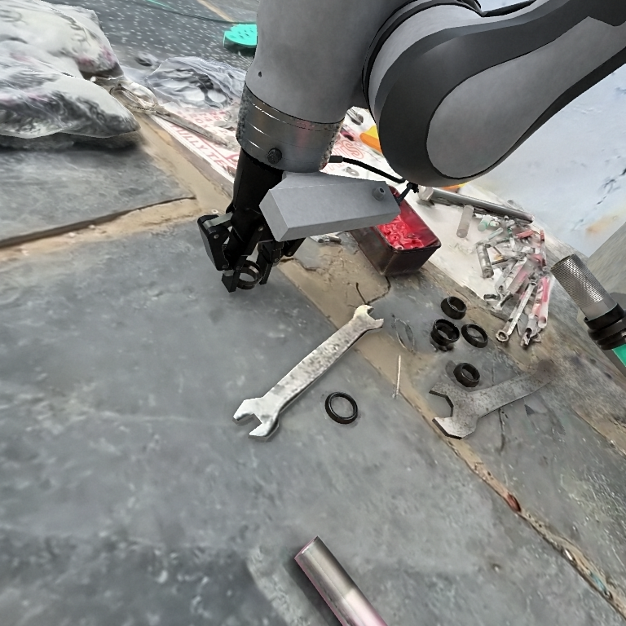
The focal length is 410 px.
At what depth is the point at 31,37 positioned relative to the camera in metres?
0.68

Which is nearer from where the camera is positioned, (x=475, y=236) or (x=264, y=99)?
(x=264, y=99)

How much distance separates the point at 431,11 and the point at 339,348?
12.77 inches

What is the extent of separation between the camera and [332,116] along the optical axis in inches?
12.84

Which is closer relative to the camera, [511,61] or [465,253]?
[511,61]

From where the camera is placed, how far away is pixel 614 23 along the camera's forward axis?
0.23 m

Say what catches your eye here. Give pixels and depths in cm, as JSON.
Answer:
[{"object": "pink bicycle fork", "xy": [325, 580], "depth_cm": 30.4}, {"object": "large grey wrench", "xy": [526, 383], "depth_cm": 55.0}, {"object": "long silver wrench", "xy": [363, 322], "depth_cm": 52.6}]

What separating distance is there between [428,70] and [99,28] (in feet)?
2.81

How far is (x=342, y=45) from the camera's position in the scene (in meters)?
0.28

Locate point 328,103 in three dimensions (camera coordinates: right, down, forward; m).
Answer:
(0.012, -0.162, 0.318)

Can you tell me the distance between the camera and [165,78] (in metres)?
0.79

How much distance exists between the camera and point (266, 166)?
14.20 inches

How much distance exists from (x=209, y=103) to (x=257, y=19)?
54.3 cm

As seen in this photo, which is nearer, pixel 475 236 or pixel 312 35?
pixel 312 35

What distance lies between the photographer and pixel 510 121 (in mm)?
249

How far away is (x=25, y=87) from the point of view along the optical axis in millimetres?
537

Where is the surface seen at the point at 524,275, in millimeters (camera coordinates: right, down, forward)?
(389, -70, 754)
